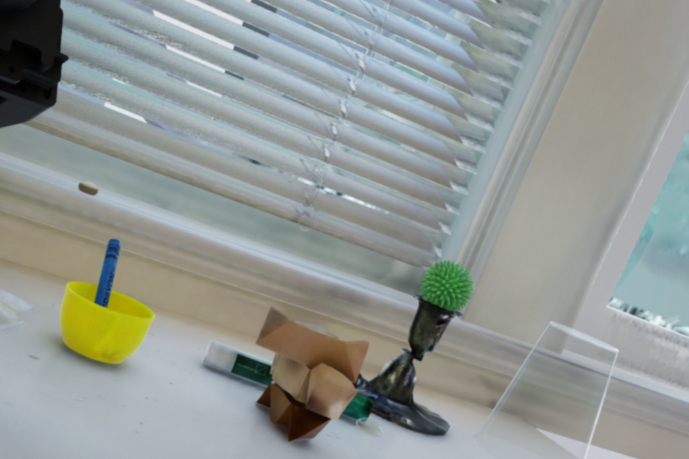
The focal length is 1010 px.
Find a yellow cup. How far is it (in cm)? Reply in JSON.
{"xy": [92, 332], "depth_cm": 58.7}
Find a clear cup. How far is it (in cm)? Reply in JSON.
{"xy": [573, 365], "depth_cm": 74.4}
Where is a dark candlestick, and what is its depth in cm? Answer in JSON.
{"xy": [400, 375], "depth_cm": 76.5}
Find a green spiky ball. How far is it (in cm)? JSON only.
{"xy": [448, 295], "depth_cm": 75.1}
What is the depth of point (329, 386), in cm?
58.3
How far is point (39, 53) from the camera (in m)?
0.428
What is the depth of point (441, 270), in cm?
75.7
